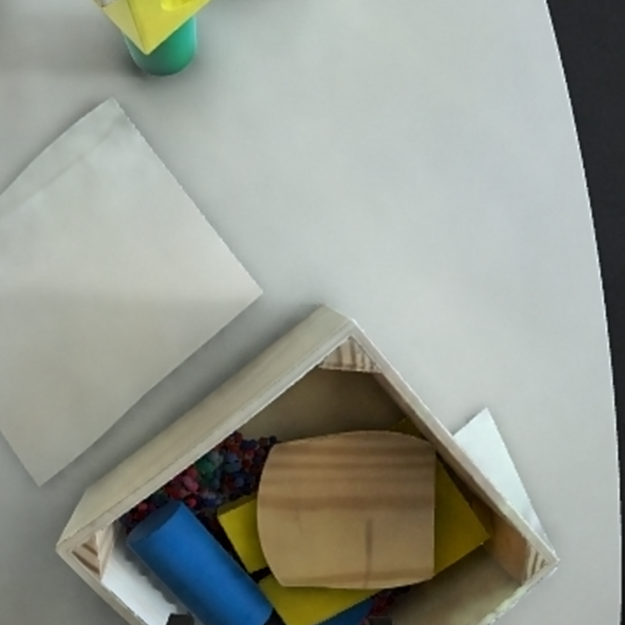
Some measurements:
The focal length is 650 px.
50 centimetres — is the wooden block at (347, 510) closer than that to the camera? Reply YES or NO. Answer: YES.
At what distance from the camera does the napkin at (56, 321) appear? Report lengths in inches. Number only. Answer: 10.1
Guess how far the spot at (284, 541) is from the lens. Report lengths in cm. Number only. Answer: 24.8
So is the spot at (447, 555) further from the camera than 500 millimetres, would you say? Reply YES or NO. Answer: NO.
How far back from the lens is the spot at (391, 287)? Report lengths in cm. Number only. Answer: 27.8
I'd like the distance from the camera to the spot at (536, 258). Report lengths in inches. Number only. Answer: 11.3
